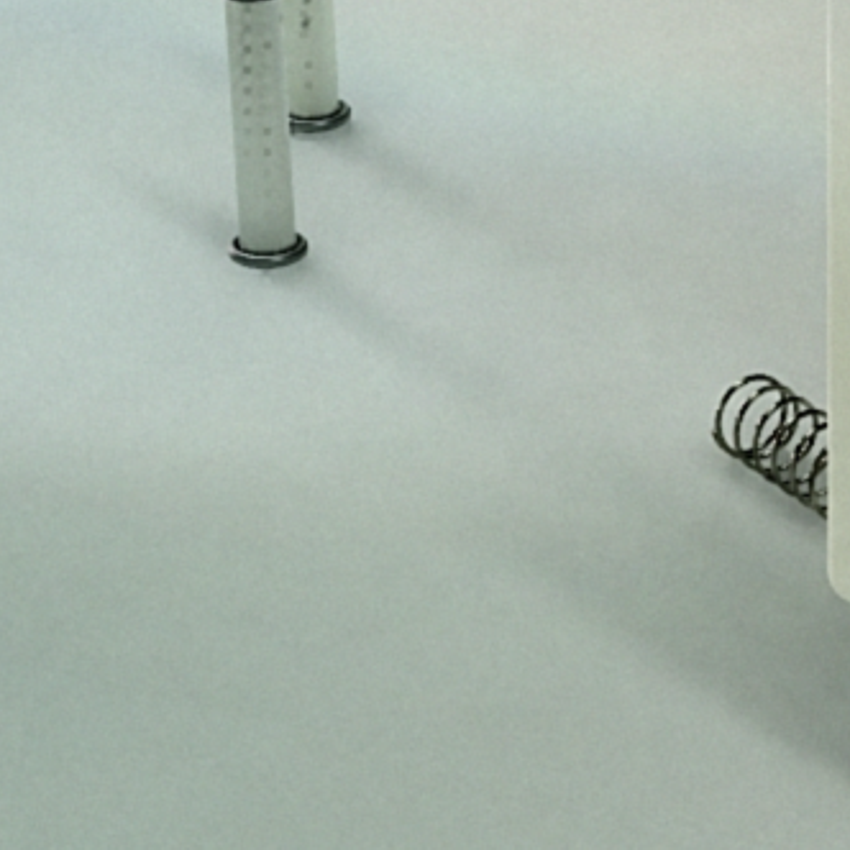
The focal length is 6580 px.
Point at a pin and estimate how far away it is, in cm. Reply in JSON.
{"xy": [257, 134], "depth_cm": 122.7}
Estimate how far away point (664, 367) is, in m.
1.192
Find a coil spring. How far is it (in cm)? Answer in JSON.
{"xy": [736, 451], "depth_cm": 115.2}
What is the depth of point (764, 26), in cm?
134.2
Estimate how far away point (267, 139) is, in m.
1.228
